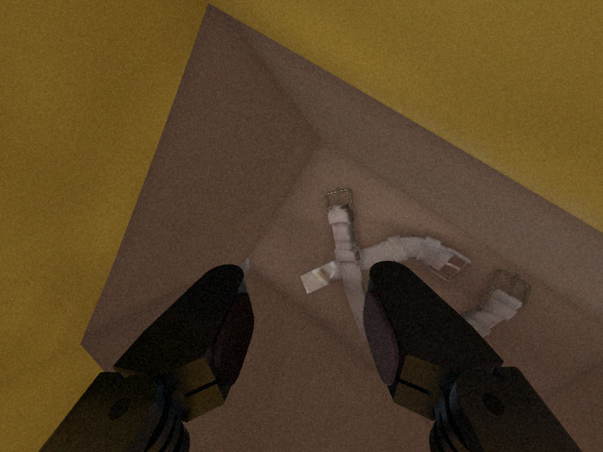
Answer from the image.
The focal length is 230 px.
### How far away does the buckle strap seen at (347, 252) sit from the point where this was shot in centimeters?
21.0 centimeters.

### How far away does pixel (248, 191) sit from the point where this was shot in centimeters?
16.2 centimeters.

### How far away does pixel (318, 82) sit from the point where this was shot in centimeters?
7.3 centimeters.

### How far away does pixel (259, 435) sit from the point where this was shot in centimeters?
14.7 centimeters.

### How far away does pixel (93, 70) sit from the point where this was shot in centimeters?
5.0 centimeters.

